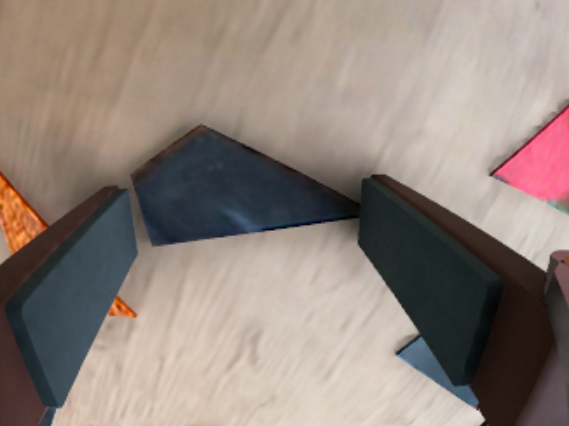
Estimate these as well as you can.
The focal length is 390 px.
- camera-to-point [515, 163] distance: 10.7 centimetres
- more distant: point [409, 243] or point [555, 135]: Point [555, 135]
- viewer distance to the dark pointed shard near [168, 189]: 9.7 centimetres
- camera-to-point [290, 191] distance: 10.1 centimetres
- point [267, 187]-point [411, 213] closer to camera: Point [411, 213]
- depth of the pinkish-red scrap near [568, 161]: 10.9 centimetres
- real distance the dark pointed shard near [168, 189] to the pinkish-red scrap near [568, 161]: 13.0 centimetres
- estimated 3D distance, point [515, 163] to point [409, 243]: 6.3 centimetres
